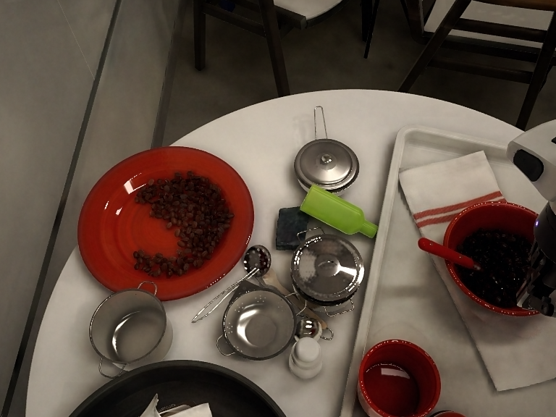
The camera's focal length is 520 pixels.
camera depth of the red plate at column 116, row 229 - 78.3 cm
which nearer the chair at column 275, row 30 vs the small silver container at column 246, row 318 - the small silver container
nearer the camera, the red mug at column 398, row 381 or the surface at column 483, row 50 - the red mug at column 398, row 381
the silver metal container at column 115, row 337 or the surface at column 118, row 130 farther away - the surface at column 118, row 130
d(the red mug at column 398, row 381, the small silver container at column 246, row 318) - 21.3 cm
